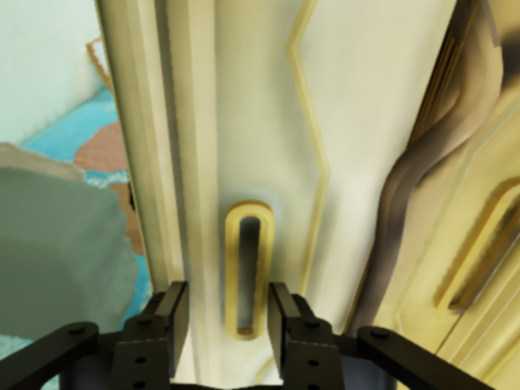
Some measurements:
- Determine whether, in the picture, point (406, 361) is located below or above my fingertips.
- Below.
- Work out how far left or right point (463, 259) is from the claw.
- 10.8 centimetres to the right.
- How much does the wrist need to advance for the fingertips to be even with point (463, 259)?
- 1.8 centimetres.
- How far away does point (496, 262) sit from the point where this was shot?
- 16.0 centimetres.
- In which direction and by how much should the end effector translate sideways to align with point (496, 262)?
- 12.2 centimetres to the right.
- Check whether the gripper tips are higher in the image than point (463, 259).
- No.
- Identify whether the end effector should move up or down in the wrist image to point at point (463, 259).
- Up.
